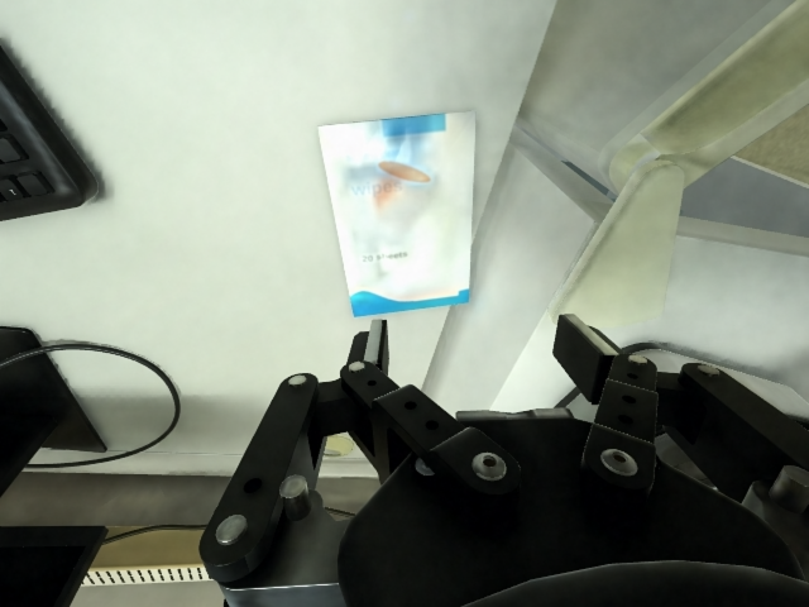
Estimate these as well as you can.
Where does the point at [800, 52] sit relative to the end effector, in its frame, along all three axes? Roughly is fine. Right: 16 cm; up: 12 cm; forward: 5 cm.
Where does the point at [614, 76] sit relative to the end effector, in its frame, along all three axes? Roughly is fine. Right: 11 cm; up: 13 cm; forward: 13 cm.
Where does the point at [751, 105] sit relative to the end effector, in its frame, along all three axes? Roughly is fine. Right: 14 cm; up: 10 cm; forward: 5 cm.
